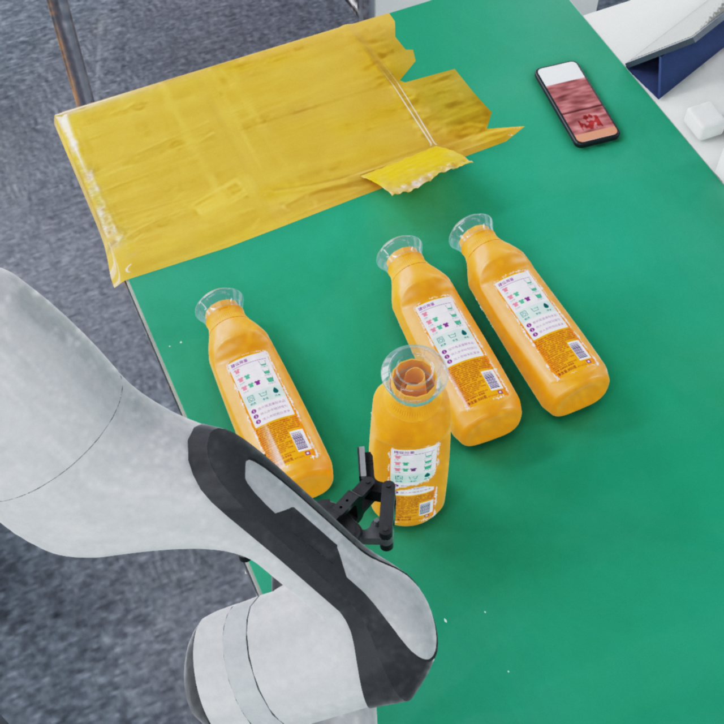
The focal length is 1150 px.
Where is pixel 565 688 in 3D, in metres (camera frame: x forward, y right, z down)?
(1.194, 0.212, 0.340)

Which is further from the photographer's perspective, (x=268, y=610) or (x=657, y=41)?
(x=657, y=41)

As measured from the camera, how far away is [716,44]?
1.716 metres

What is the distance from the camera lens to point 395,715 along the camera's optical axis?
46.43 inches

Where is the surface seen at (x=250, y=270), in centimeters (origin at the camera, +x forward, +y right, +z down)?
(150.0, -14.5, -12.0)

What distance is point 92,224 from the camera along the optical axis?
96.74 inches

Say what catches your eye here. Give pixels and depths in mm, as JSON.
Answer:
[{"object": "yellow sheet", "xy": [326, 101], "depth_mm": 1665}, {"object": "orange bottle", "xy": [487, 385], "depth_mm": 1319}, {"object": "smartphone", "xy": [582, 127], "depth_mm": 1627}, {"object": "tablet", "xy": [702, 38], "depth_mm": 1687}]

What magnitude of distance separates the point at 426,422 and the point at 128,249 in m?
0.591

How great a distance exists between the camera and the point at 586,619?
1235 millimetres

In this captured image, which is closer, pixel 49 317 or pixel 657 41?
pixel 49 317

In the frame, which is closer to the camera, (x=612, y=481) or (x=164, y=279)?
(x=612, y=481)

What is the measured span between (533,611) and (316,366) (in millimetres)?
399

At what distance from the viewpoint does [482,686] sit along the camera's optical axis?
3.922ft

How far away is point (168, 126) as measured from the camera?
163.9 cm

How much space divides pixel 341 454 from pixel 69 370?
73.7 centimetres

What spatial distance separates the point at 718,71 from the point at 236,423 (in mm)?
929

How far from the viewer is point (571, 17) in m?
1.770

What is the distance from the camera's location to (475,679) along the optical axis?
3.937 ft
